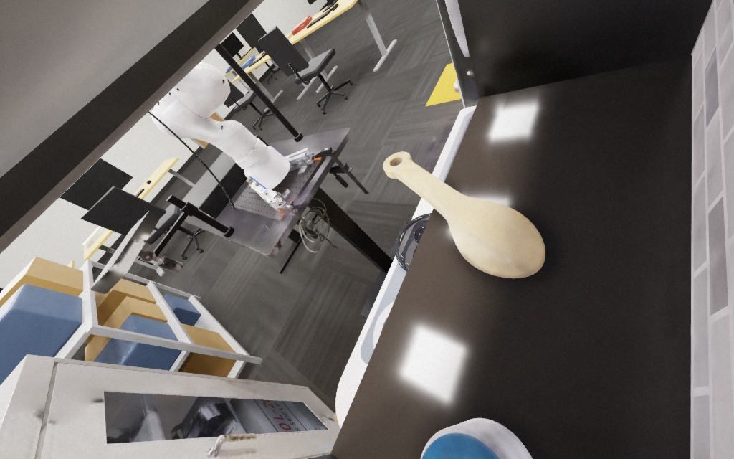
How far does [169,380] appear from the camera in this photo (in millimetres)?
816

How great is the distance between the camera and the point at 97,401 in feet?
1.966

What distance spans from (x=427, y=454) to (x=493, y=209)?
0.420 ft

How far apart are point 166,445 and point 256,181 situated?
757 mm

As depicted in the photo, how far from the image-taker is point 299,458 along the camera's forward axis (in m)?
0.768

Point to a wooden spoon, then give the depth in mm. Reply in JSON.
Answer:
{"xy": [505, 243], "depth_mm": 141}

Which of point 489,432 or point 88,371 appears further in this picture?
point 88,371

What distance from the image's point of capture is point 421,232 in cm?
40.4

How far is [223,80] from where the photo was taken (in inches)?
28.25

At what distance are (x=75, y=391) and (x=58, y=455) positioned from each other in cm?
20.6

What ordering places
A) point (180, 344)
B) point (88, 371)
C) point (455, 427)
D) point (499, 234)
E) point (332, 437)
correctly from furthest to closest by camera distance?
point (180, 344)
point (332, 437)
point (88, 371)
point (499, 234)
point (455, 427)

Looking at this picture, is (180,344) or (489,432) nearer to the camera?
(489,432)

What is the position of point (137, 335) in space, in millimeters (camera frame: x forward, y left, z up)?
(1127, 1049, -484)

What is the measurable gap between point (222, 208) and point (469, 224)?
1.328m

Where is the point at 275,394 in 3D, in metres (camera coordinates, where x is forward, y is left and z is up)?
(1.084, 0.403, -0.728)

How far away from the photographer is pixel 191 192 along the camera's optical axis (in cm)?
137.3

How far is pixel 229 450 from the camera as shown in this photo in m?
0.658

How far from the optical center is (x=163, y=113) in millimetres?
699
